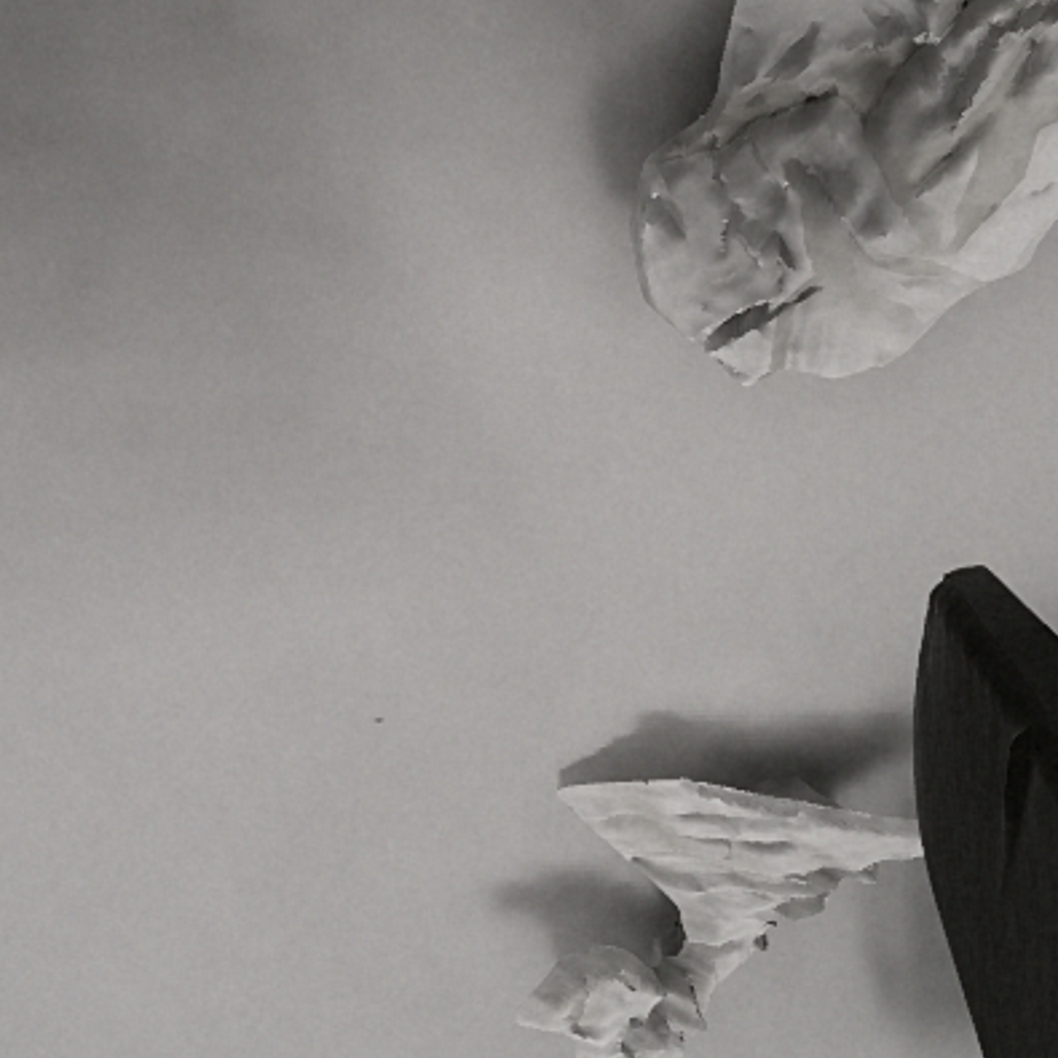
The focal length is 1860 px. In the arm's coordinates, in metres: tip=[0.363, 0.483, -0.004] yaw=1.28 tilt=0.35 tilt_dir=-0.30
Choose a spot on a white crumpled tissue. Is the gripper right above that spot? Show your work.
White crumpled tissue: at (893, 46)
Where the gripper would land: (432, 159)
Offset right in the picture: about 0.051 m
Offset up in the picture: about 0.022 m
Picture right, in the arm's axes = (cos(yaw), sin(yaw)) = (cos(1.28), sin(1.28)) = (0.287, 0.958)
Picture up, in the arm's axes = (-sin(yaw), cos(yaw)) = (-0.958, 0.287)
Move = offset right * picture right + offset up * picture up = 0.051 * (0.287, 0.958) + 0.022 * (-0.958, 0.287) = (-0.006, 0.055) m
New position = tip + move = (0.363, 0.483) + (-0.006, 0.055) = (0.357, 0.538) m
Distance to move = sqrt((-0.006)^2 + 0.055^2) = 0.055 m
Lined up (within 0.02 m)? 0.055 >= 0.02, so no
